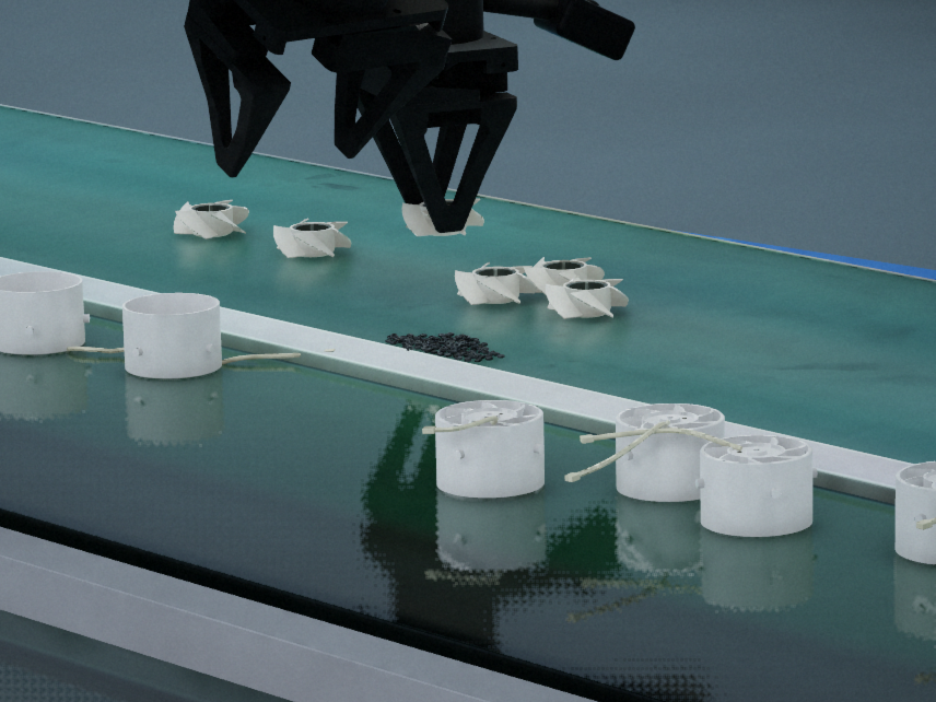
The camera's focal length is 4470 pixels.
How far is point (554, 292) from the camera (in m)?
2.37
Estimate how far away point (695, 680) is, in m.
1.78
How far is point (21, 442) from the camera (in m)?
2.17
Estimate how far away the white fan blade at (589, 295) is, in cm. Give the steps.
Physical size ≈ 4.1 cm
Opposite edges: (548, 298), (625, 294)
Size in the image = √((625 - 548)² + (298 - 294)²) = 77 px
Distance = focal length · physical size / size in the image = 4470 · 4.1 / 77 = 238.0 cm
